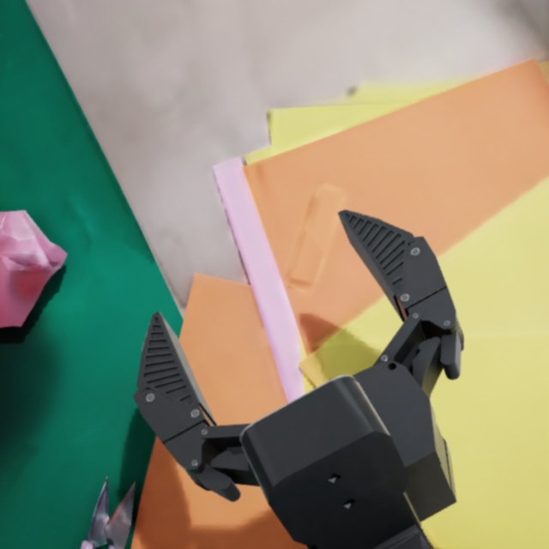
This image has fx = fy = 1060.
- estimated depth of the pink handled thread snips @ (x=111, y=529): 26.4 inches.
- distance camera to the long pink paper strip @ (x=277, y=302): 27.3 inches.
- estimated depth of the surface at (x=314, y=257): 27.4 inches.
- closer to viewer the surface at (x=159, y=337) vs the surface at (x=51, y=218): The surface at (x=159, y=337).
- nearer item, the surface at (x=388, y=437) vs the surface at (x=93, y=365): The surface at (x=388, y=437).
- farther from viewpoint the surface at (x=452, y=226) vs the surface at (x=328, y=449): The surface at (x=452, y=226).
- spatial distance the surface at (x=159, y=337) to the pink handled thread snips @ (x=111, y=529): 7.2 inches.
